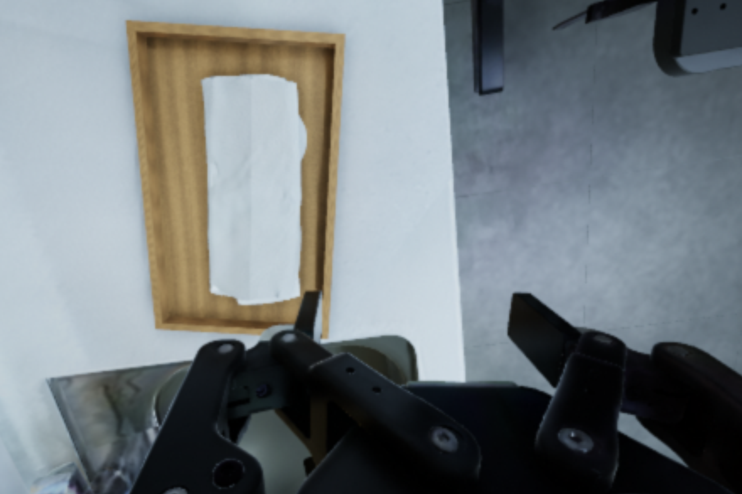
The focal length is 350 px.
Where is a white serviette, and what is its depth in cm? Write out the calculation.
Position in the image: (267, 120)
Opposite edges: (252, 74), (262, 303)
Span in the image = √((262 − 252)² + (303 − 74)²) = 229 px
Actual span ≈ 22.0 cm
Depth = focal length × actual span / span in the image = 350 × 22.0 / 229 = 33.6 cm
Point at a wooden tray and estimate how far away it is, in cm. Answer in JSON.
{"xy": [333, 196], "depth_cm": 34.6}
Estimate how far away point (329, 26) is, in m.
0.328
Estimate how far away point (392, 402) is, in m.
0.078
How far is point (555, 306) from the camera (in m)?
1.337
